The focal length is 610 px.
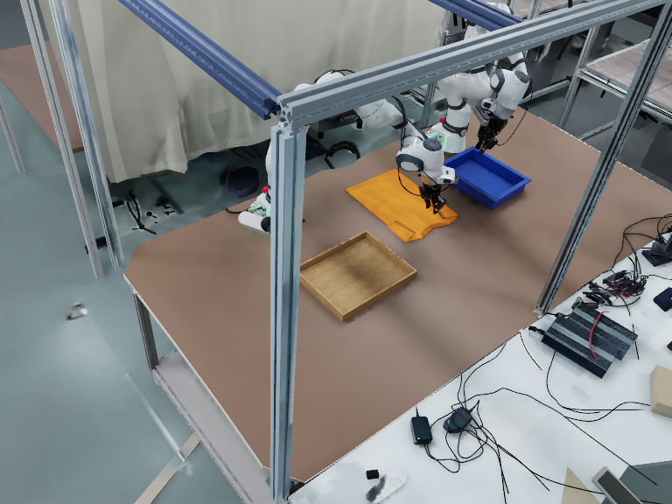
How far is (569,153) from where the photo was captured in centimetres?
318.2

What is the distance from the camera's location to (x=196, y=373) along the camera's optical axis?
79.38 inches

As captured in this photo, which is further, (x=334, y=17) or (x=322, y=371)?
(x=334, y=17)

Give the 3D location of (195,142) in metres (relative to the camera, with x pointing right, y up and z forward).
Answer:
(-0.721, 0.564, 3.141)

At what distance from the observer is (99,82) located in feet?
8.67

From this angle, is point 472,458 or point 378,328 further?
point 378,328

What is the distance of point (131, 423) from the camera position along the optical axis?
266.8cm

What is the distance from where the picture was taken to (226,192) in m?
3.91

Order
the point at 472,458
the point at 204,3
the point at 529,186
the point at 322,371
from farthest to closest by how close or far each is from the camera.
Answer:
1. the point at 529,186
2. the point at 204,3
3. the point at 322,371
4. the point at 472,458

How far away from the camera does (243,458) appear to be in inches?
96.83

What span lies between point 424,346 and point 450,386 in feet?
0.57

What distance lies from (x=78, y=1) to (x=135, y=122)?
1.945ft

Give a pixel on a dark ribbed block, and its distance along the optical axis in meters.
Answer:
(609,332), 2.217 meters

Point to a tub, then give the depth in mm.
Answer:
[494,179], 2948 mm

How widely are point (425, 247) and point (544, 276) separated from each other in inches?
19.38

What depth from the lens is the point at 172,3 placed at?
2630 millimetres

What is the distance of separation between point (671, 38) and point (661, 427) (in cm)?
121.0

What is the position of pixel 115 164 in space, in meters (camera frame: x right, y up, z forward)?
(-1.055, 0.420, 2.921)

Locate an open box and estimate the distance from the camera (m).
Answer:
(332,277), 2.378 m

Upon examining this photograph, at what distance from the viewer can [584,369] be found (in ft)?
7.05
